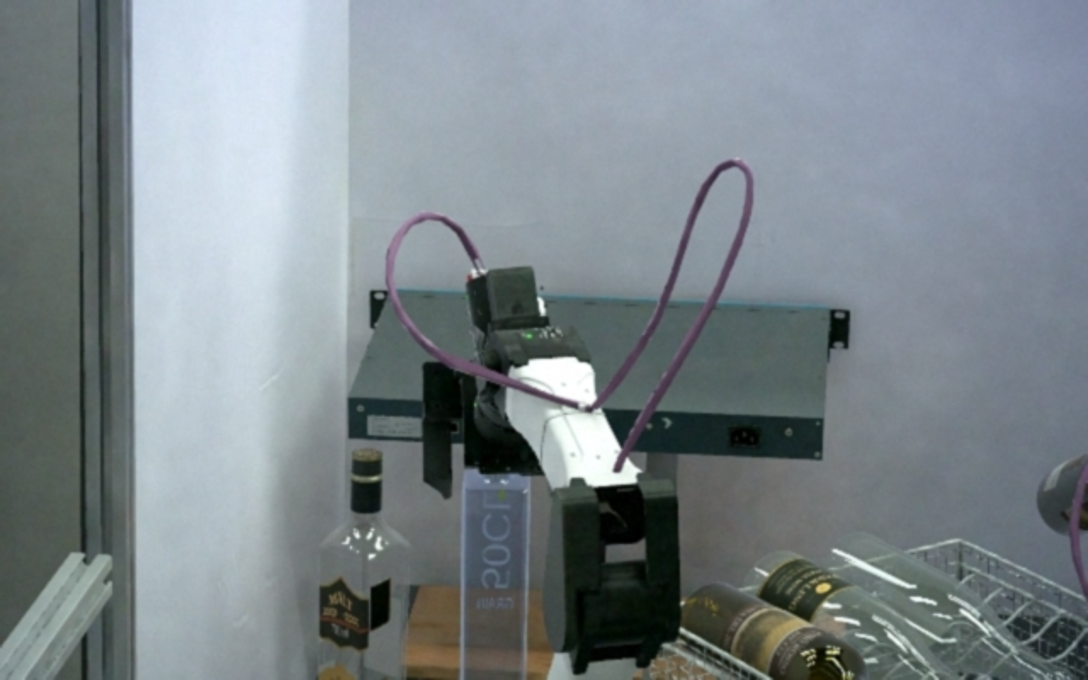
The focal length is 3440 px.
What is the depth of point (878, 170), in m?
3.384
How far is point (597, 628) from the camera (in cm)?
254.7
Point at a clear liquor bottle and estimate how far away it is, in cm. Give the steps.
Location: (369, 650)
Opposite edges: (319, 575), (409, 578)
Size in pixels = √((409 - 319)² + (578 - 575)²) = 90 px
Physical size ≈ 8.1 cm
Depth = focal length × physical size / size in pixels = 3440 × 8.1 / 90 = 309.6 cm
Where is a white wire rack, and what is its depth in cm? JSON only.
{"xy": [1003, 585], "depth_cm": 322.5}
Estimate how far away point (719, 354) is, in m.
3.282
